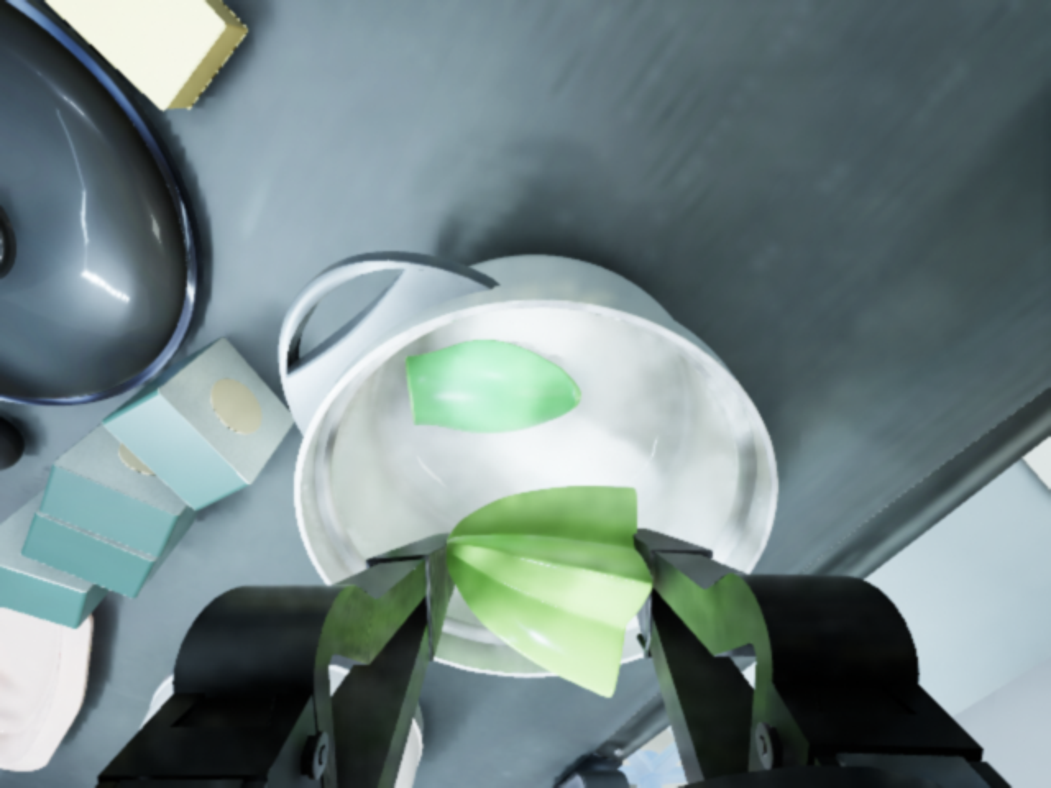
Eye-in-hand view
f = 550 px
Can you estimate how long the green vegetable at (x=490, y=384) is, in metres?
0.053 m
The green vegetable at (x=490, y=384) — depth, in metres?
0.169 m
